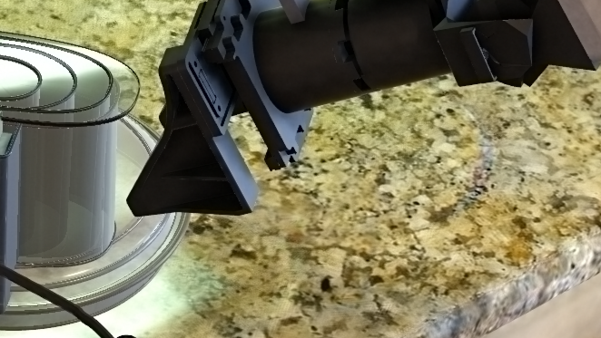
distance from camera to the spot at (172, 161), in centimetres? 197 centimeters
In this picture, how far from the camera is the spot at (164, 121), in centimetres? 206 centimeters
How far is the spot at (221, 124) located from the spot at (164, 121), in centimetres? 13 centimeters
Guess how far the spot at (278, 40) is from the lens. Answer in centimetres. 194 centimeters
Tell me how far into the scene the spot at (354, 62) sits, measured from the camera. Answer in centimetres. 193 centimeters
